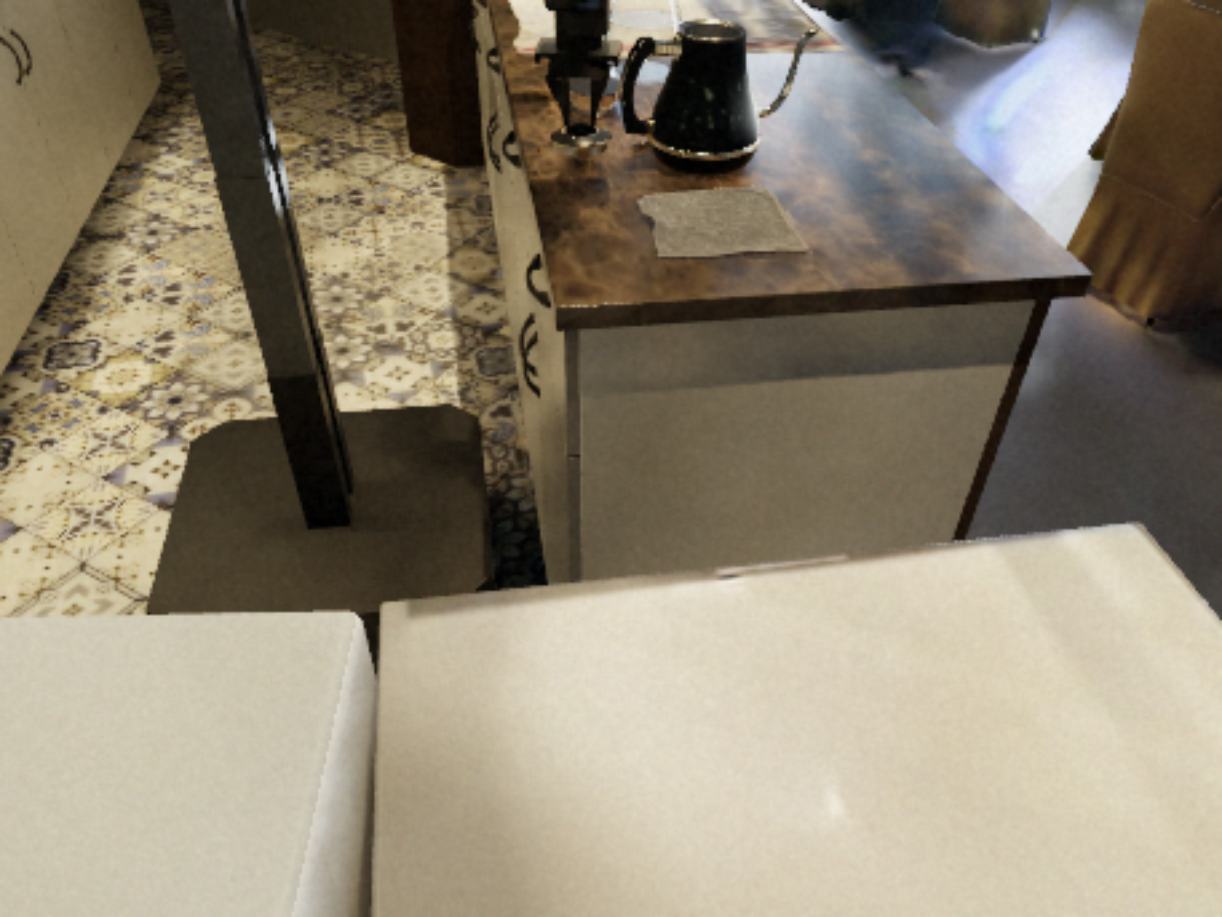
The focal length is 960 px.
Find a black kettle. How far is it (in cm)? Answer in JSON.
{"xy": [712, 60], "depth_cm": 124.0}
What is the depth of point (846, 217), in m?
1.240
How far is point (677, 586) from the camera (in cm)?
94.9
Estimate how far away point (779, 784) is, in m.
0.788
